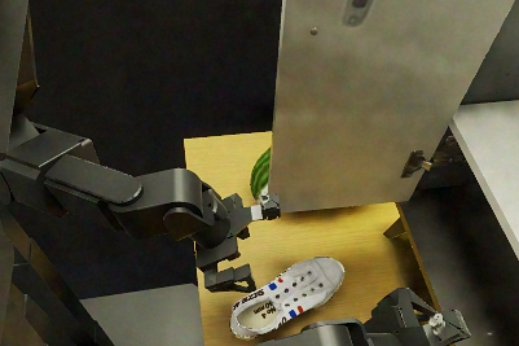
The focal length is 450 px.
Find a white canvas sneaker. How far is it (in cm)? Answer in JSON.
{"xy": [287, 293], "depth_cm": 82.2}
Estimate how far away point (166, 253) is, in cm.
173.7
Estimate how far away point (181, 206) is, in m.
0.542
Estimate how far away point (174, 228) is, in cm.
56.0
